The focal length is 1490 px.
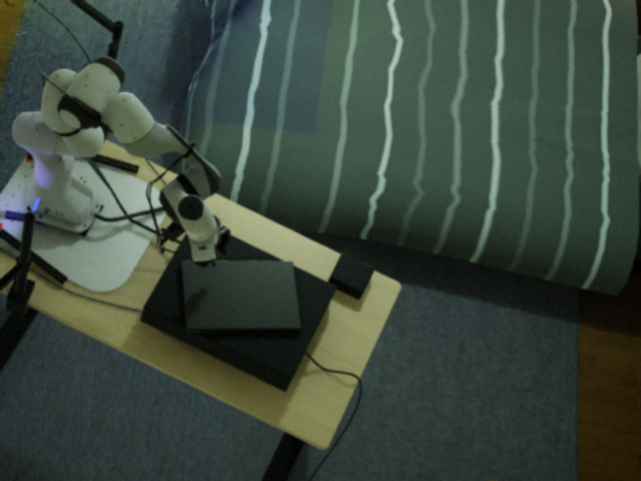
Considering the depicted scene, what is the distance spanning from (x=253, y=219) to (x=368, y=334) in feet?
1.678

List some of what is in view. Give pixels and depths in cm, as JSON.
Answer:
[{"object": "laptop", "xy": [245, 298], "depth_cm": 438.7}]

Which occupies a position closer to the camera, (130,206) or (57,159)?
(57,159)

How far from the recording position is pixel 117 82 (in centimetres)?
394.4

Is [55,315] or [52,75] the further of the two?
[55,315]

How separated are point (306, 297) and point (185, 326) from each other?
389 mm

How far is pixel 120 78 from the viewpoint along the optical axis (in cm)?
394.9

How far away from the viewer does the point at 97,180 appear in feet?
15.106

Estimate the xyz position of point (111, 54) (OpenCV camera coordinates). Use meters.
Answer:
(-0.610, -0.542, 4.352)

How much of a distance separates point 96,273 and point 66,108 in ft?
2.370

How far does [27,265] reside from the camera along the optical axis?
4179 mm

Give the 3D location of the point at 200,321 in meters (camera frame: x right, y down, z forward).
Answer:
(-0.346, 0.233, 4.316)

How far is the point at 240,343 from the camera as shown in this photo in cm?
433.3

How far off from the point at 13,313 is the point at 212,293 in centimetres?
60.0

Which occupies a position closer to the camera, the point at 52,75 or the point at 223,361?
the point at 52,75

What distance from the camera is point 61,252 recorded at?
14.600ft

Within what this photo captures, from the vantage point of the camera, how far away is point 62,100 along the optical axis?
12.726ft

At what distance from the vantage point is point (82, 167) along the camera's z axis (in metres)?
4.616
